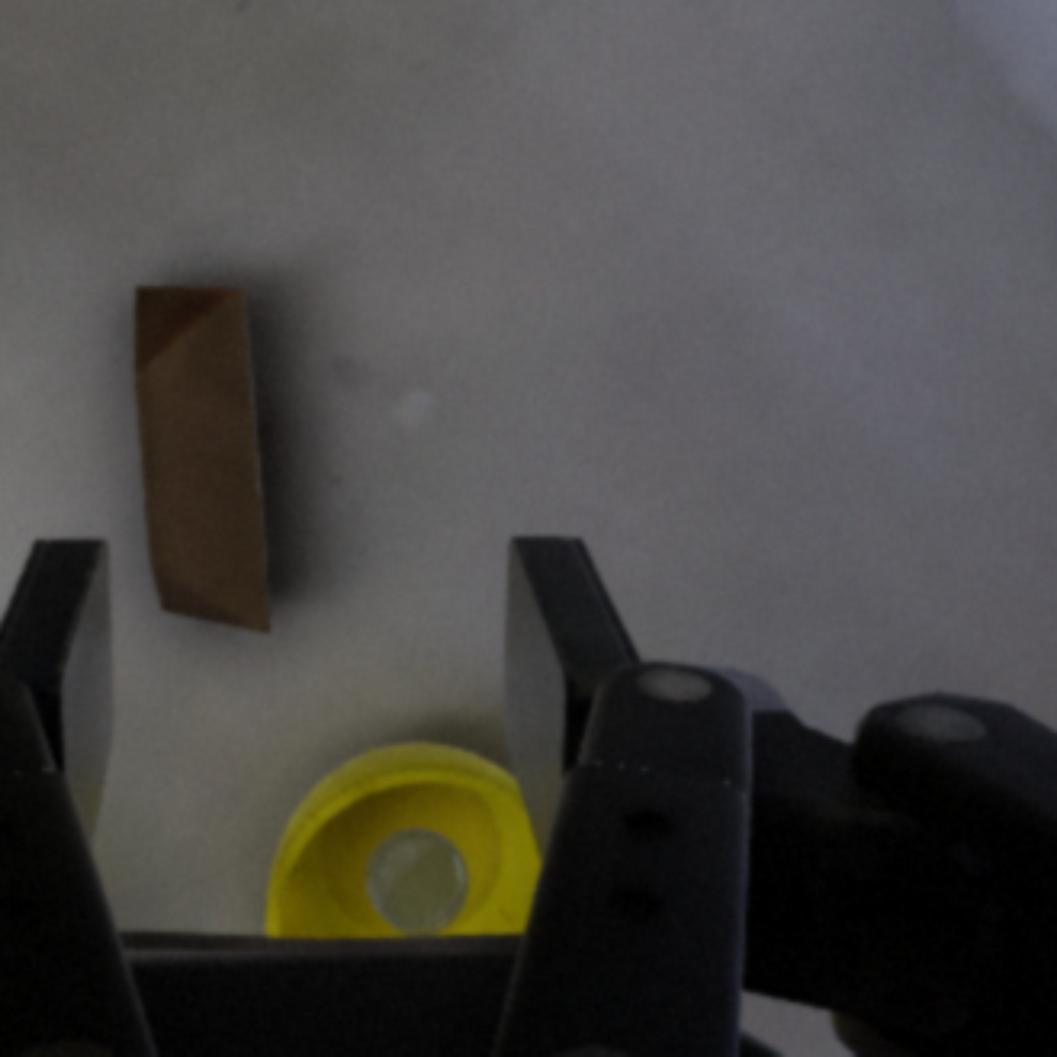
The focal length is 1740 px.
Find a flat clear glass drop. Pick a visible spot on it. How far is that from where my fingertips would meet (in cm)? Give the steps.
Where the fingertips would meet: pixel (312, 623), depth ≈ 18.2 cm
Flat clear glass drop: pixel (403, 878), depth ≈ 33.2 cm
Forward = object depth - fingertip depth = 33.2 - 18.2 = 15.0 cm
Right of the fingertips ≈ 1.8 cm
Down from the fingertips ≈ 7.7 cm
Distance = sqrt(forward^2 + right^2 + down^2) = sqrt(15.0^2 + 1.8^2 + 7.7^2) = 17.0 cm
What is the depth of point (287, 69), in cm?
33.5
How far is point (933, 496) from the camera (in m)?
0.346
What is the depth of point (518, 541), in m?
0.175
